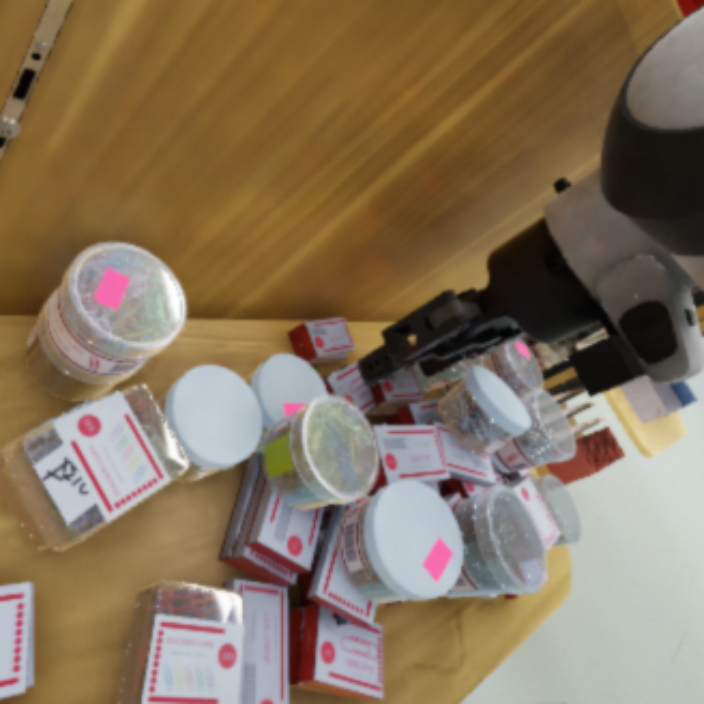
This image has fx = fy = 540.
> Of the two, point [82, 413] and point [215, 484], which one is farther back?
point [215, 484]
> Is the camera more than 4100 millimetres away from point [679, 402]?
no
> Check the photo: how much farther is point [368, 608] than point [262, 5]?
about 141 millimetres
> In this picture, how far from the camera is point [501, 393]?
about 435 millimetres
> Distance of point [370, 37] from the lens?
about 210 millimetres
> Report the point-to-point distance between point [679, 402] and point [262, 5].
about 1940 millimetres
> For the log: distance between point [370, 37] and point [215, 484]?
about 263 millimetres
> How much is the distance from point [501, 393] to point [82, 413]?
about 306 millimetres
